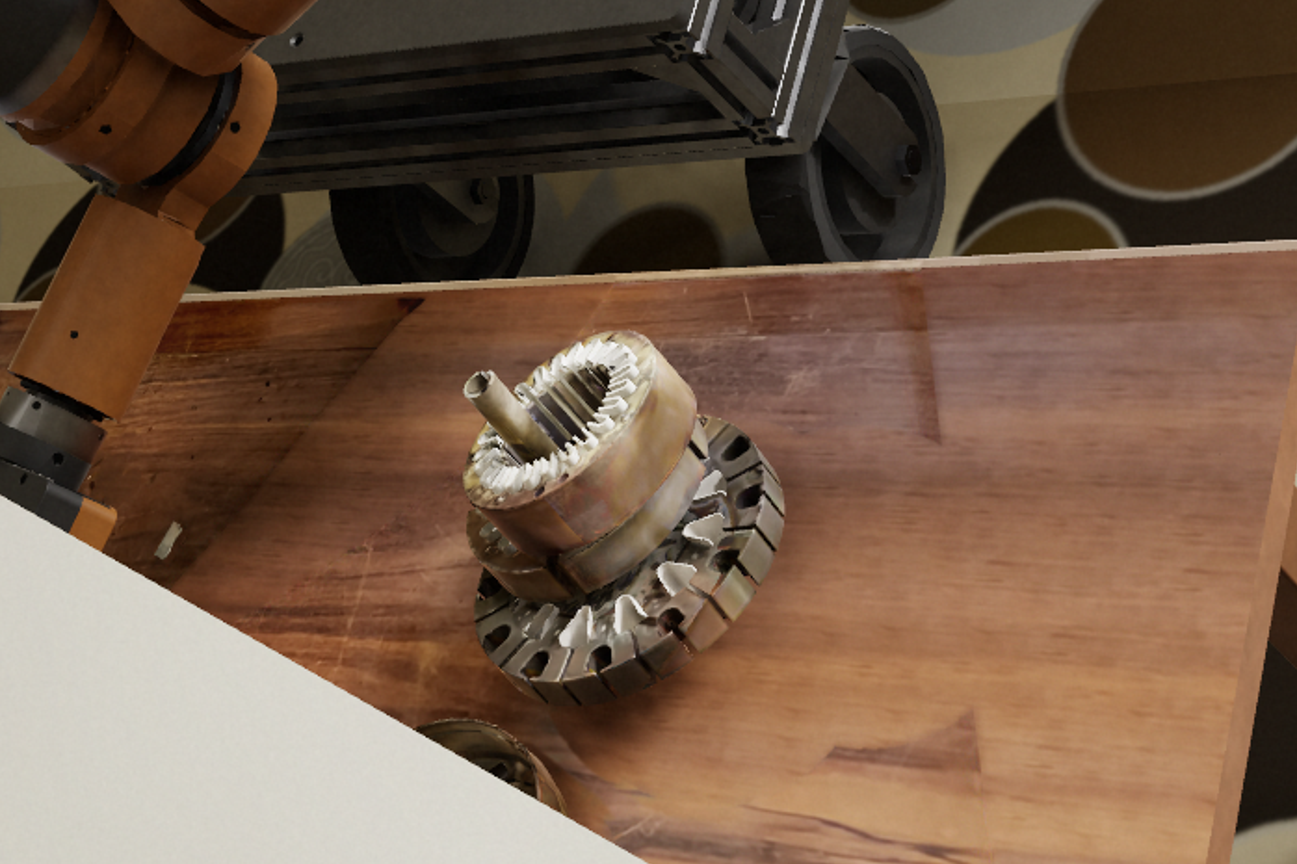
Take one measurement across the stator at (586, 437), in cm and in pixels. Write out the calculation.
True size ≈ 9.2 cm
Edges: (496, 528), (665, 359)
Size in the image = √((665 - 496)² + (528 - 359)²) = 239 px
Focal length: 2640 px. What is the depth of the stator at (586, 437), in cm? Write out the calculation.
Distance from the camera = focal length × true size / size in the image = 2640 × 9.2 / 239 = 101.6 cm
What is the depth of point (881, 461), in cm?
106.2
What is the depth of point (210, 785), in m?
0.533
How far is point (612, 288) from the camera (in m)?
1.185
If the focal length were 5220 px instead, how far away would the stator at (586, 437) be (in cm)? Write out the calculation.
Distance from the camera = focal length × true size / size in the image = 5220 × 9.2 / 239 = 200.9 cm
